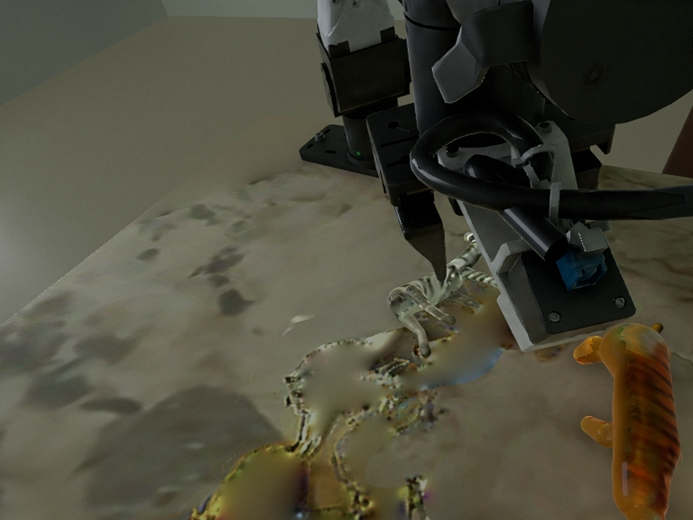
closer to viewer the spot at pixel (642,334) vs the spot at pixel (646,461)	The spot at pixel (646,461).
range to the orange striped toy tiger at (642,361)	27.7 cm.
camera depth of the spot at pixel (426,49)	18.9 cm.
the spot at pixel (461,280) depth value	39.7 cm.
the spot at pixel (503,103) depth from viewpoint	19.5 cm.
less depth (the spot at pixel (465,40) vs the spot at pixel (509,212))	The spot at pixel (465,40).
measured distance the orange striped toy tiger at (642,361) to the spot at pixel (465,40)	24.0 cm.
